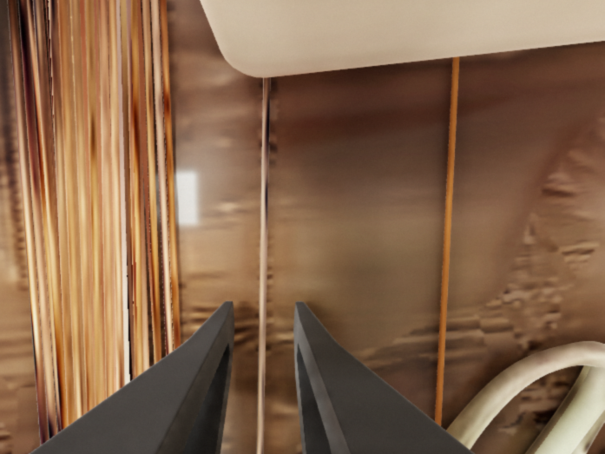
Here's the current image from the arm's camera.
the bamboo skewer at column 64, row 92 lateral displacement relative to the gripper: left by 7.0 cm
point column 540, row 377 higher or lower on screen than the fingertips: lower
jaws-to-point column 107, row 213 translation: left by 5.6 cm, up by 3.4 cm, forward by 1.5 cm
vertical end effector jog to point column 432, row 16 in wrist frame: up by 9.0 cm
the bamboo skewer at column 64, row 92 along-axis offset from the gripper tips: 3.6 cm
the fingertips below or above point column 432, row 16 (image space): below
